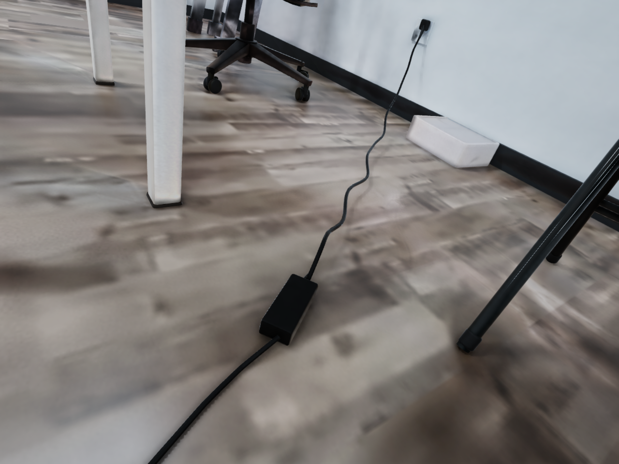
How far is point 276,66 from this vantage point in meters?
1.474

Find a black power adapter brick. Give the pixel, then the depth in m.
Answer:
[287, 303], 0.504 m

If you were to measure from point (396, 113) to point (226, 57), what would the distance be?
79.4cm

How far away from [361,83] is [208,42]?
759 millimetres

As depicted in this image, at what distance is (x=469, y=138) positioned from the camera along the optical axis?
1.253m

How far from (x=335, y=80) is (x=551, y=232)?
1.693 meters

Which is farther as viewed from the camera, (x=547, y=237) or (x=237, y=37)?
(x=237, y=37)

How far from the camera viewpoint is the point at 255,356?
443 millimetres

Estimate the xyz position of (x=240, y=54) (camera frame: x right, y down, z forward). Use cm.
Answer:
(-27.7, -70.8, 143.5)

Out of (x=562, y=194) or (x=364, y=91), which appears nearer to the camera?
(x=562, y=194)

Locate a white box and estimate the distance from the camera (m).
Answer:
(437, 140), 1.271 m

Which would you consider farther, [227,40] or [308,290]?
[227,40]

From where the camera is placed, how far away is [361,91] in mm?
1825

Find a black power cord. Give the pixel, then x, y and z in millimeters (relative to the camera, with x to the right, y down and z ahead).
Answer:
(425, 26), at (470, -831, 1452)

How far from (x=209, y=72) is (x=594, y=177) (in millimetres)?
1196

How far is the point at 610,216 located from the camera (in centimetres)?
69.3

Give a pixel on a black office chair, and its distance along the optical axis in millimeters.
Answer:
(248, 50), 1499 millimeters

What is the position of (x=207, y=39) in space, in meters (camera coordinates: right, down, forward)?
(-0.421, -0.795, 1.487)

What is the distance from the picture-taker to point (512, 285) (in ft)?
1.705

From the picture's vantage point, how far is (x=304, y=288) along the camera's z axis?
0.536 metres

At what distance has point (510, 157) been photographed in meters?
1.292
